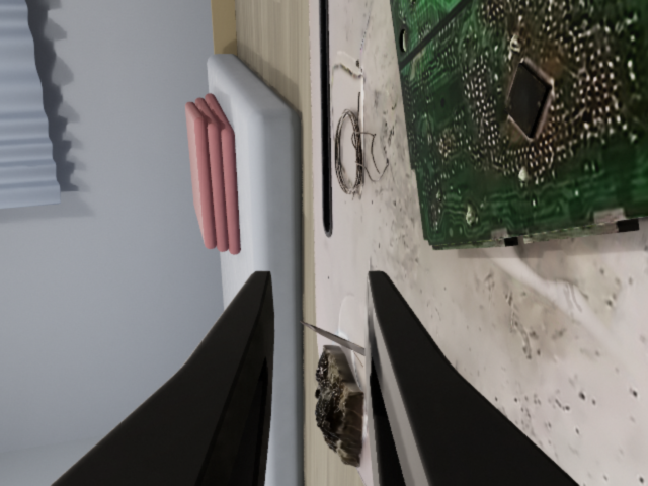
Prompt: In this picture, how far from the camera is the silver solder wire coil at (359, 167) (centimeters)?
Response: 34.1 centimeters from the camera.

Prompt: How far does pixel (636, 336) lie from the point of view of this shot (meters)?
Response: The depth is 0.150 meters.

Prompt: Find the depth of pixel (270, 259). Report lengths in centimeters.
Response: Roughly 169.1 centimeters.

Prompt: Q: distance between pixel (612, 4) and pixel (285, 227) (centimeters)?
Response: It comes to 154.3 centimeters.

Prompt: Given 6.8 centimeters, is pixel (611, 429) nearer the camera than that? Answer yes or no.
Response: no

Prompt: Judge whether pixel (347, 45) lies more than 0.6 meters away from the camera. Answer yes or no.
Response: no

